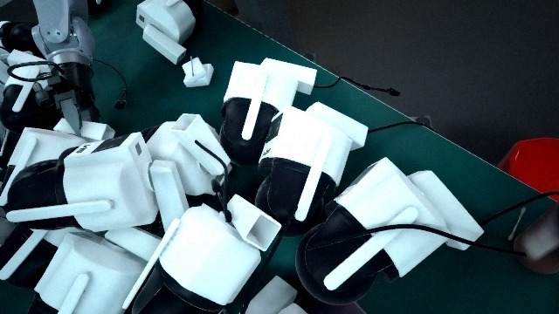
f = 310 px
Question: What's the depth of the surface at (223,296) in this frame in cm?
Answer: 36.5 centimetres.

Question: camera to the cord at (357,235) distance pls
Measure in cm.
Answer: 31.5 centimetres.

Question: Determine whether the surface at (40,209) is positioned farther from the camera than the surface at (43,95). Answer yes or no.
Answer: No.

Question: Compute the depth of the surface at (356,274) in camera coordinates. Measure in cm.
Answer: 32.4 centimetres.

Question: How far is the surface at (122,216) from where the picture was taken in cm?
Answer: 38.6 centimetres.

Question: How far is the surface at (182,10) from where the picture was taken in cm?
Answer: 75.0 centimetres.

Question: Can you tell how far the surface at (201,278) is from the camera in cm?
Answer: 35.0 centimetres.

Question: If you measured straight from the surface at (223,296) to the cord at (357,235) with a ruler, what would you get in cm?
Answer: 17.5 centimetres.

